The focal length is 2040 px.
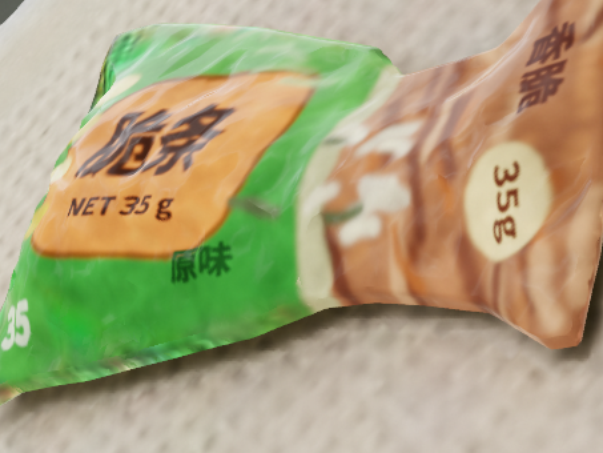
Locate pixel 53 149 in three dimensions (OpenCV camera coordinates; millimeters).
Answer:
(-71, -22, 588)

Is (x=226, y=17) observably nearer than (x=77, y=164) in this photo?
No

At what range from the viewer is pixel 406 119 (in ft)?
1.382

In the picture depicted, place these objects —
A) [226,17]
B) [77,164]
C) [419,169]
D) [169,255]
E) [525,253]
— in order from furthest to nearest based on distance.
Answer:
[226,17]
[77,164]
[169,255]
[419,169]
[525,253]

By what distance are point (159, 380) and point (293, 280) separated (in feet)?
0.182

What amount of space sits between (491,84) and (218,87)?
0.099 m

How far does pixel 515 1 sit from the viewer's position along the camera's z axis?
0.461 meters

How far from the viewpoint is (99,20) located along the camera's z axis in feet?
2.063

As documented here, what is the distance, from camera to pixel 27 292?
1.562ft

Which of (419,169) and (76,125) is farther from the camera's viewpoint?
(76,125)

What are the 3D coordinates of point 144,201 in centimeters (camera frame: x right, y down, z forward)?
(-3.5, -0.5, 45.4)

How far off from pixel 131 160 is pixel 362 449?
0.112 meters

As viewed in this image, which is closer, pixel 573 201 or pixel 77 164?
pixel 573 201

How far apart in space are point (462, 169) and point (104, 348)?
0.355 feet

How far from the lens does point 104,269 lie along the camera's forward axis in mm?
457

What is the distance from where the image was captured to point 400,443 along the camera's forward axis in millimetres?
384

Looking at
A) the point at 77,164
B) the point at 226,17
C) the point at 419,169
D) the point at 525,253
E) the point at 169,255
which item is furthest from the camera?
the point at 226,17

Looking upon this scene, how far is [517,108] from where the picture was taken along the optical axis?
0.396 meters

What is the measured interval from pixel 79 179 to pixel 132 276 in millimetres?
35

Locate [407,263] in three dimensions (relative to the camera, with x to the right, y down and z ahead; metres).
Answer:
(0.021, 0.007, 0.398)

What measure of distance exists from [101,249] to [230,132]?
40 mm

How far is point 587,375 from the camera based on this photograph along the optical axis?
35.9 cm

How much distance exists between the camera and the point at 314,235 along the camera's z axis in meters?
0.418
